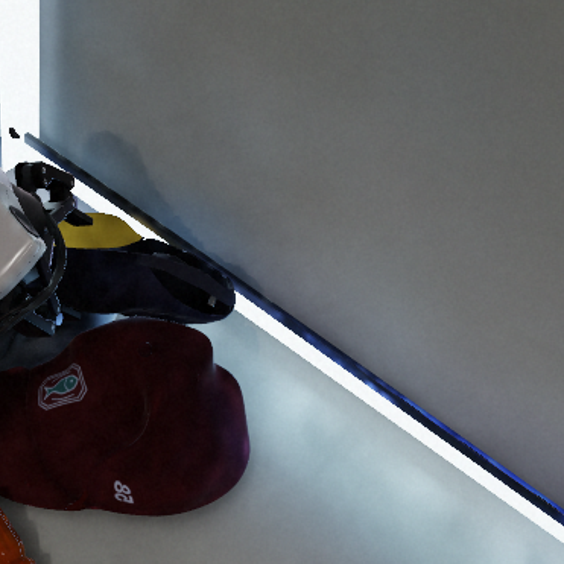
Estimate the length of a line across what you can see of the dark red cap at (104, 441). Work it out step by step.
True size: about 16.9 cm
Edges: (100, 509), (112, 321)
Size in pixels = sqrt((112 - 100)^2 + (509 - 321)^2) = 188 px
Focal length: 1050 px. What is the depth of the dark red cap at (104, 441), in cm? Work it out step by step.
Depth = focal length * true size / size in pixels = 1050 * 16.9 / 188 = 94.4 cm
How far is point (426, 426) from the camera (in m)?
1.019
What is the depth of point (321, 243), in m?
1.006
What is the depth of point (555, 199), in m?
0.799
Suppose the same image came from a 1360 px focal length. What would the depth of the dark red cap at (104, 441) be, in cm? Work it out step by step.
Depth = focal length * true size / size in pixels = 1360 * 16.9 / 188 = 122.3 cm
